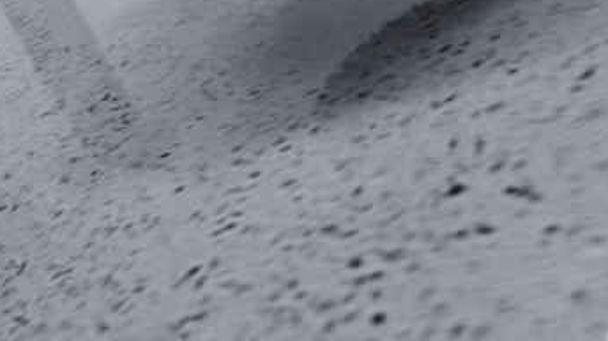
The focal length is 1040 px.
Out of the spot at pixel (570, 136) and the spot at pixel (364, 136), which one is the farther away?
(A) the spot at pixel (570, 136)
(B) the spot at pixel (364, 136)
(B) the spot at pixel (364, 136)
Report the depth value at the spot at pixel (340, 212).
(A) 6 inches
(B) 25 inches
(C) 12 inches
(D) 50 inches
(A) 6 inches
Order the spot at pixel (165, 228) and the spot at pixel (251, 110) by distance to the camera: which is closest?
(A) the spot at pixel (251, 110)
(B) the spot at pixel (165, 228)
(B) the spot at pixel (165, 228)
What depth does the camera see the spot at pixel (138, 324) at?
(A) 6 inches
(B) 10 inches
(A) 6 inches
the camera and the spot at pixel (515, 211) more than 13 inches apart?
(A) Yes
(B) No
(B) No
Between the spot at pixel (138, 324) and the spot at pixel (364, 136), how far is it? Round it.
2 inches
